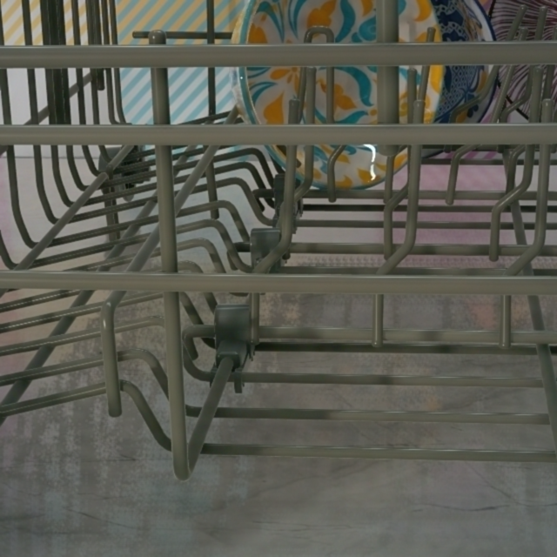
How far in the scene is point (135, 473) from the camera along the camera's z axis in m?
0.47

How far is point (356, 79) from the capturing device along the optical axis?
2.299 feet

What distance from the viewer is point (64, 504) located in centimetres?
44.7

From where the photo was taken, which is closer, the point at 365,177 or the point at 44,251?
the point at 365,177

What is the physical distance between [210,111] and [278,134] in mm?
469

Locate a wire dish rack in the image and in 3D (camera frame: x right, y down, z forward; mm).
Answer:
(234, 365), at (-15, 30, 463)

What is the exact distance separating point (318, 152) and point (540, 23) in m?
0.13

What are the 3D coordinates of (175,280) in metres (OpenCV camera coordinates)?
(-0.027, 0.001, 0.356)

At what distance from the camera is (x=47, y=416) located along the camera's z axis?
0.52 m

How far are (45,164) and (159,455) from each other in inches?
18.53

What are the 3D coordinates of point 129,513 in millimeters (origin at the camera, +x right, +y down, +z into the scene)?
(-48, 76, 440)

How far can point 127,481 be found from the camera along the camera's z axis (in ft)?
1.51

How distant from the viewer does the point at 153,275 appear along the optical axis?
14.07 inches

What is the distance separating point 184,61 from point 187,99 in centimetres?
58.9

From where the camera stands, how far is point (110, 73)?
76.7 centimetres

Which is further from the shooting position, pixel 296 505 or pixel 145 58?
pixel 296 505

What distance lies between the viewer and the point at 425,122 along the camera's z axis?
68.0 cm

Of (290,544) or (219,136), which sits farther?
(290,544)
